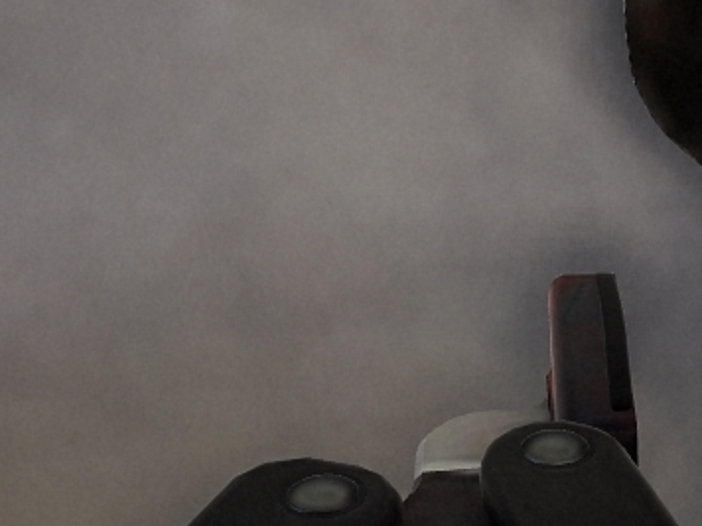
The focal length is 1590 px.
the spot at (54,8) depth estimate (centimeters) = 16
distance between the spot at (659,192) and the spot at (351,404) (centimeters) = 5
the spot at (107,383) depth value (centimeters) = 19
